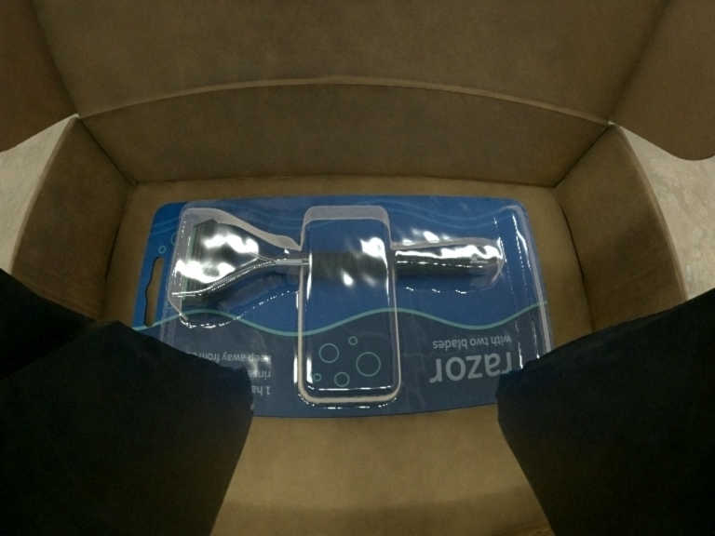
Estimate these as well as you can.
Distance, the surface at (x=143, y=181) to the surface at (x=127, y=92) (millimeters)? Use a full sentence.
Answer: From the surface at (x=143, y=181) to the surface at (x=127, y=92) it is 66 millimetres.
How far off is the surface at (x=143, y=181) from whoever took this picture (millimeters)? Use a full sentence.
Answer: The distance from the camera to the surface at (x=143, y=181) is 160 millimetres.
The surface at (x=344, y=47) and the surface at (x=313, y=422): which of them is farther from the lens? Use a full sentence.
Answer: Checking the surface at (x=344, y=47) against the surface at (x=313, y=422), the farther from the camera turns out to be the surface at (x=313, y=422).
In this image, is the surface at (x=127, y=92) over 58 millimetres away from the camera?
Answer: Yes
